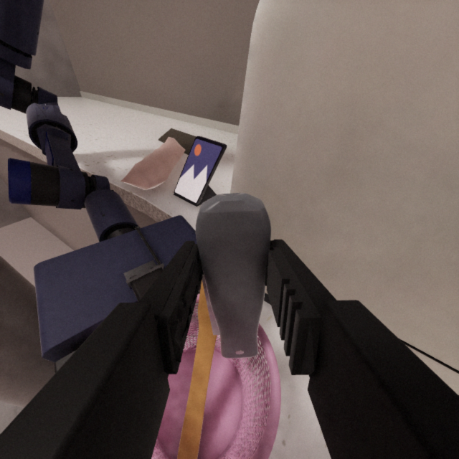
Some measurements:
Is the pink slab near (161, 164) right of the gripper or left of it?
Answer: left
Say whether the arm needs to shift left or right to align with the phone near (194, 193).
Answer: left
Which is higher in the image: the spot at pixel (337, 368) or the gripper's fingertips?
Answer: the gripper's fingertips
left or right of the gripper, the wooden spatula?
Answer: left
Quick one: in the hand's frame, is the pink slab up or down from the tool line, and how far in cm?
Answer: 4.0 up
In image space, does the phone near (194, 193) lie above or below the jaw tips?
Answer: above
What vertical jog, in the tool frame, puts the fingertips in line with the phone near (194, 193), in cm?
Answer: 1.8 down
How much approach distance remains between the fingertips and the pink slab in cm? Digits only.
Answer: 38.7
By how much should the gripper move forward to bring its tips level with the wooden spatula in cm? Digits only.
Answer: 0.6
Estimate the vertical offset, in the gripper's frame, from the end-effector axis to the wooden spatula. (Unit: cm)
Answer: 12.9 down
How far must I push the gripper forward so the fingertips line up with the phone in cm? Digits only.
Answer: 30.5
